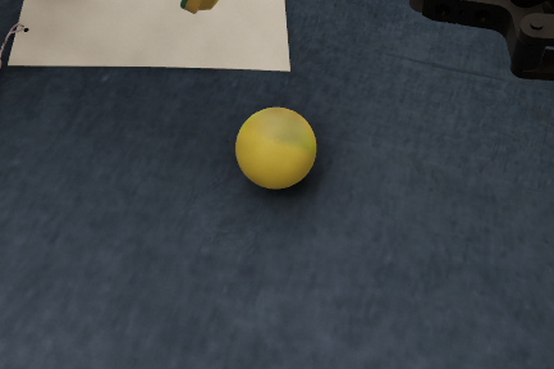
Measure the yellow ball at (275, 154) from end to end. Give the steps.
Actual size ≈ 4.9 cm
Endpoints: (275, 107), (275, 189)
Size in pixels = 189 - 107 = 82 px
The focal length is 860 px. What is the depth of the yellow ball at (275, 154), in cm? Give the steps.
Distance from the camera = focal length × actual size / size in pixels = 860 × 4.9 / 82 = 51.4 cm
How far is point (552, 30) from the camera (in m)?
0.323
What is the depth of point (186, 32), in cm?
61.2
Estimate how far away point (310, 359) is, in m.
0.495
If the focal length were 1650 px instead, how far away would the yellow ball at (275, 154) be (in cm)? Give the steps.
Distance from the camera = focal length × actual size / size in pixels = 1650 × 4.9 / 82 = 98.6 cm
